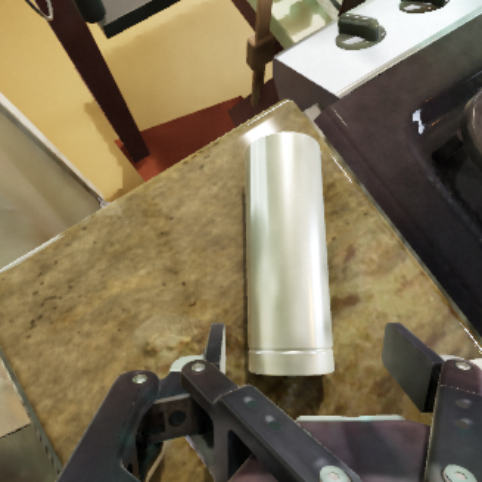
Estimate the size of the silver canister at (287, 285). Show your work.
True size: about 15.1 cm
Edge pixels: (279, 132), (292, 375)
Size in pixels = sqrt((292 - 279)^2 + (375 - 132)^2) = 243 px
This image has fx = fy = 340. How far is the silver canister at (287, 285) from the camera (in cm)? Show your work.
Distance from the camera = focal length * true size / size in pixels = 340 * 15.1 / 243 = 21.1 cm
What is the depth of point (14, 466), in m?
0.197
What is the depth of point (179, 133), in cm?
109.0
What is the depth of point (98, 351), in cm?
24.3
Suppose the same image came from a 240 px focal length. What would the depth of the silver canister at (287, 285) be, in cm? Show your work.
Distance from the camera = focal length * true size / size in pixels = 240 * 15.1 / 243 = 14.9 cm
